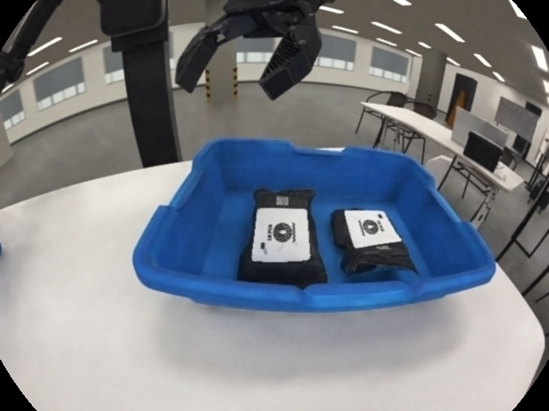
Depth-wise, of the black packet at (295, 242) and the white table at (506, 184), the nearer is the black packet.
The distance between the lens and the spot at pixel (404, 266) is 18.3 cm.
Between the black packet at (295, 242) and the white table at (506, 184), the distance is 111.5 cm.
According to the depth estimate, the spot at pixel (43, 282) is 15.6 cm from the camera.
